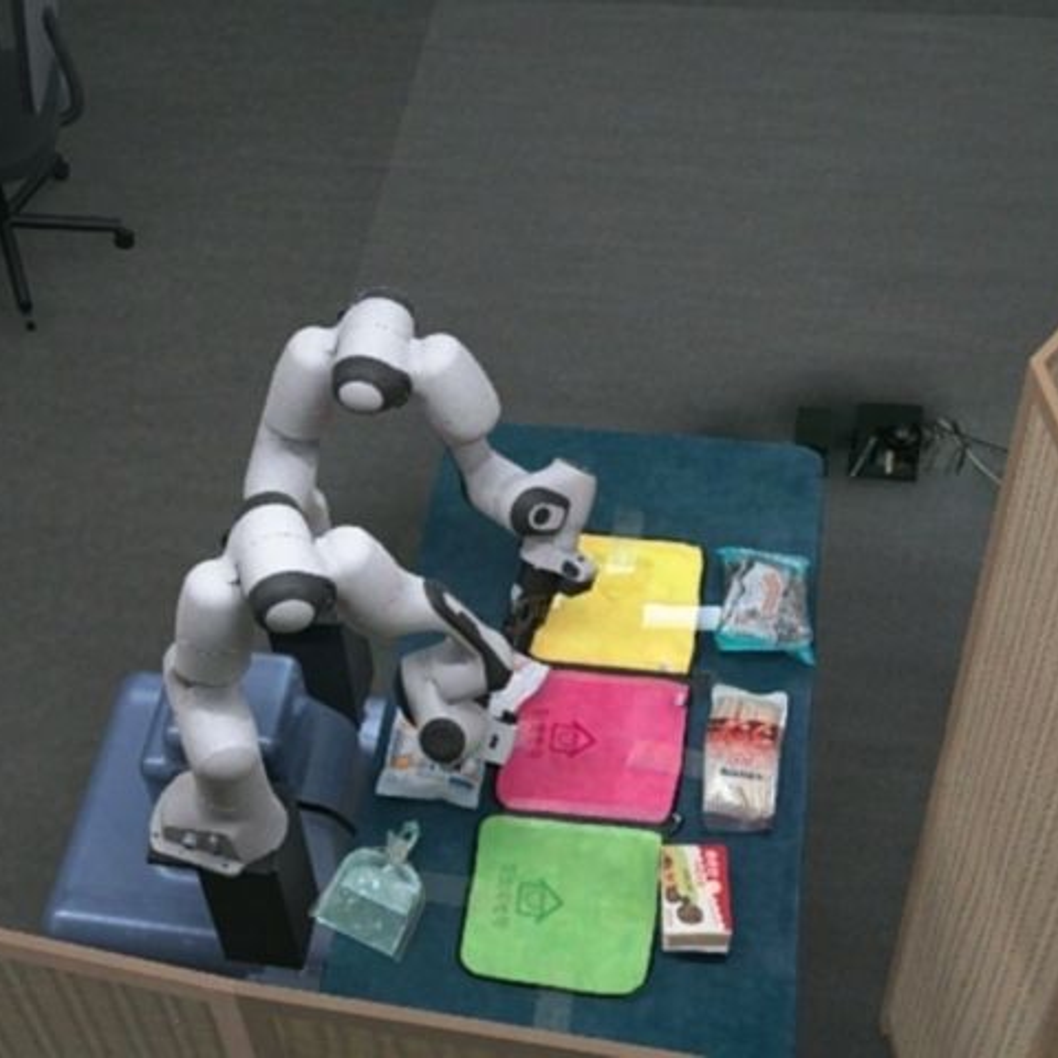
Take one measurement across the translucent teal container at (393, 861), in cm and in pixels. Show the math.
True size: about 21.2 cm
Opposite edges: (353, 938), (415, 820)
Size in pixels = sqrt((415 - 353)^2 + (938 - 820)^2) = 133 px
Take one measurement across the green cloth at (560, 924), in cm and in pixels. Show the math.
True size: about 30.2 cm
Opposite edges: (460, 915), (656, 934)
Size in pixels = sqrt((656 - 460)^2 + (934 - 915)^2) = 197 px
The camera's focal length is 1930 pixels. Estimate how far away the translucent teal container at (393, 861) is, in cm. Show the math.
Distance = focal length * true size / size in pixels = 1930 * 21.2 / 133 = 307.6 cm
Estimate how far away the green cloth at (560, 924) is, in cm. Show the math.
Distance = focal length * true size / size in pixels = 1930 * 30.2 / 197 = 295.9 cm
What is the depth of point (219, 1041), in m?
1.986
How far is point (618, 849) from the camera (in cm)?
304.5
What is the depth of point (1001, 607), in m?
2.527
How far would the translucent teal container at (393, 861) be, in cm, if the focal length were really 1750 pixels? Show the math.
Distance = focal length * true size / size in pixels = 1750 * 21.2 / 133 = 278.9 cm
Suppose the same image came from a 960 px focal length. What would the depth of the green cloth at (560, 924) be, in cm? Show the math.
Distance = focal length * true size / size in pixels = 960 * 30.2 / 197 = 147.2 cm
